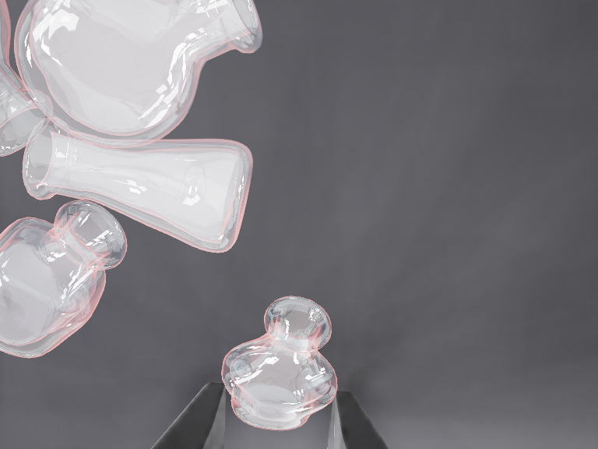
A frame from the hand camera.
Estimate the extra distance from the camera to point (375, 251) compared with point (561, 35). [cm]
2.1 cm
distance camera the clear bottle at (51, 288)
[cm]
8.1 cm
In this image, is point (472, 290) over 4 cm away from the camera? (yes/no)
yes
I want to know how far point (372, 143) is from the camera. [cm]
8.1 cm
